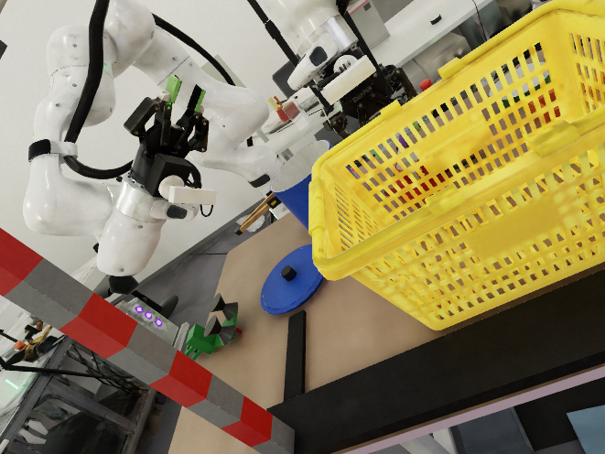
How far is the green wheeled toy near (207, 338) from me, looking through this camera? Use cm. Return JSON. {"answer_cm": 73}
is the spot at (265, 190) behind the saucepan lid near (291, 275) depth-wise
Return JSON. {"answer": true}
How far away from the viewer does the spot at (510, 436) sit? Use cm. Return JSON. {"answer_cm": 104}
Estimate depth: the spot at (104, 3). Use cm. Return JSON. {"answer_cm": 62}
